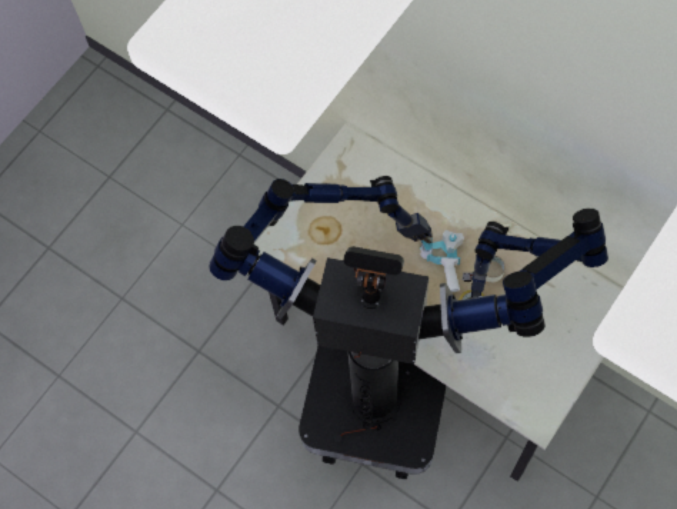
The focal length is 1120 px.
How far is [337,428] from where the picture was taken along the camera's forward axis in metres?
3.976

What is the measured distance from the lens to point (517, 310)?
303.9cm

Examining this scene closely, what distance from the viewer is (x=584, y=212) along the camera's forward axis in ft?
10.298

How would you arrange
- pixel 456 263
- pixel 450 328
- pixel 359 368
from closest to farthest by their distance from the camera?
pixel 450 328 < pixel 359 368 < pixel 456 263

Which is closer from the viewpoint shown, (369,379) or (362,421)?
(369,379)

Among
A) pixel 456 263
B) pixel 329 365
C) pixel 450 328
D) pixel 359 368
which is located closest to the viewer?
pixel 450 328

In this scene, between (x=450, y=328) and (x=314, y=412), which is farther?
(x=314, y=412)

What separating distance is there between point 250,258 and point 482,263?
2.453 ft

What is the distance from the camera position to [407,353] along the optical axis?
316.1 centimetres

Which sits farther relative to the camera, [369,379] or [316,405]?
[316,405]

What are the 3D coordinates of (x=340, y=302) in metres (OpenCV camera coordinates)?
(0.006, 0.131, 3.063)

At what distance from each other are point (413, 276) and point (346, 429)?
1.066m

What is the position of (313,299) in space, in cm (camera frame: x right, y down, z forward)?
(-7.0, 12.6, 315.0)

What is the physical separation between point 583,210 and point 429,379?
1114mm

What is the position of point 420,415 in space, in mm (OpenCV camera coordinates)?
(292, 571, 3983)

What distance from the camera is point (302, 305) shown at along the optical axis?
10.367 ft

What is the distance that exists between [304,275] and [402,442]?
1.070 meters

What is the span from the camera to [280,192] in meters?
3.331

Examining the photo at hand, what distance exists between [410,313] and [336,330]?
8.63 inches

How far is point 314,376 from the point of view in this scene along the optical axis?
405.3cm

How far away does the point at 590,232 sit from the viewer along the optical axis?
10.210 feet

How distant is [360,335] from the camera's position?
3099 mm

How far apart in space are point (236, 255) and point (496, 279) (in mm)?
1042
